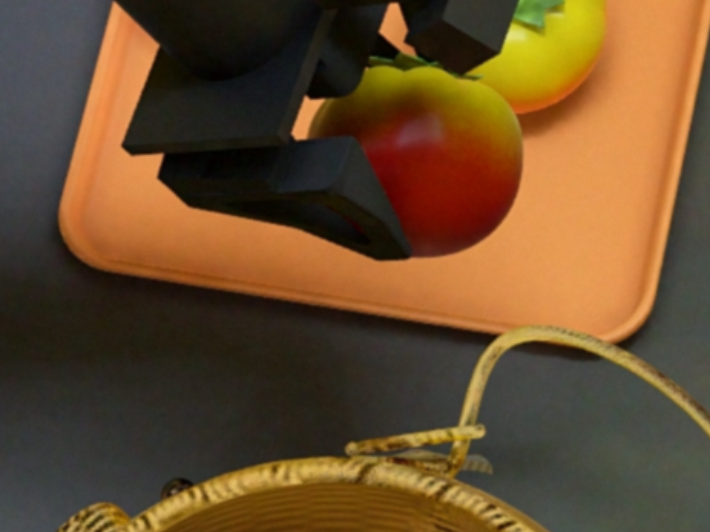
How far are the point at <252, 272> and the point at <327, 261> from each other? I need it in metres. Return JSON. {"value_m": 0.03}
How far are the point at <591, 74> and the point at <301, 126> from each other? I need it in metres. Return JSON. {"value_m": 0.11}
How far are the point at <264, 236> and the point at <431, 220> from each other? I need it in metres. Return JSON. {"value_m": 0.23}
